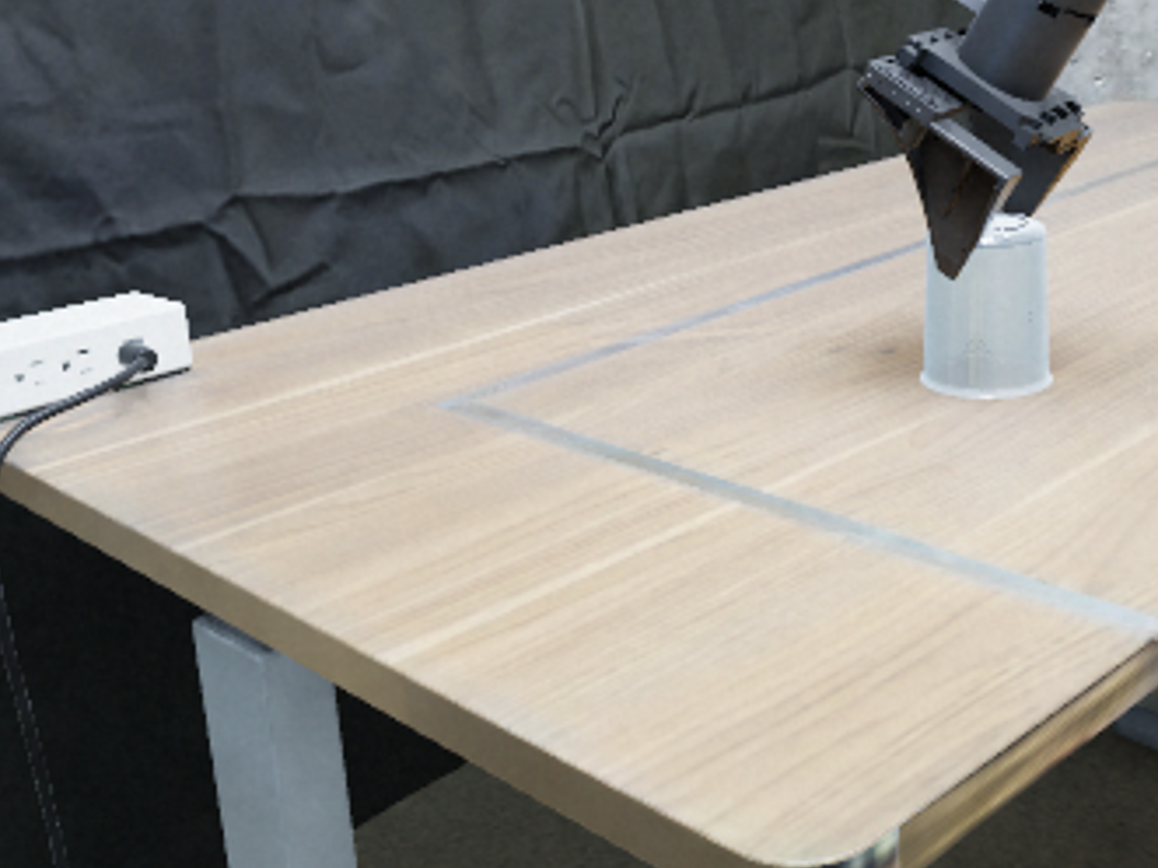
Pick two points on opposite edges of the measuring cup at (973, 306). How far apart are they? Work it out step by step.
Actual size ≈ 6.8 cm
Opposite edges: (924, 306), (1045, 306)
Apparent size = 1045 - 924 = 121 px
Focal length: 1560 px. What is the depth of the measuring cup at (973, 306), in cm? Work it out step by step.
Distance = focal length * actual size / apparent size = 1560 * 6.8 / 121 = 87.7 cm
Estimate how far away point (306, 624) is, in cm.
66.6
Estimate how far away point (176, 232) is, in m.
1.181
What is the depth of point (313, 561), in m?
0.724
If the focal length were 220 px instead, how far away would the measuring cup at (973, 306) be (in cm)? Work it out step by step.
Distance = focal length * actual size / apparent size = 220 * 6.8 / 121 = 12.4 cm
